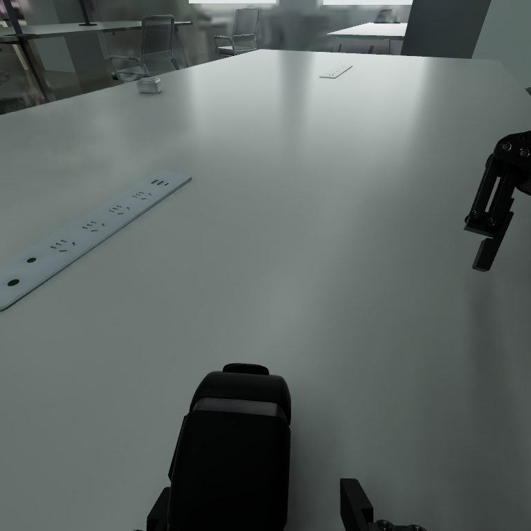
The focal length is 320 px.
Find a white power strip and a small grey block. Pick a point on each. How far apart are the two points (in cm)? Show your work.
White power strip: at (57, 255), depth ≈ 33.2 cm
Small grey block: at (144, 86), depth ≈ 92.7 cm
Difference across the image ≈ 52.4 cm
Depth difference = 92.7 − 33.2 = 59.5 cm
Straight-line distance = √(difference across the image² + depth difference²) = √(52.4² + 59.5²) = 79.3 cm
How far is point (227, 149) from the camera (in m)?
0.584
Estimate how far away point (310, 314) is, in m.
0.274
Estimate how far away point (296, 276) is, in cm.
31.3
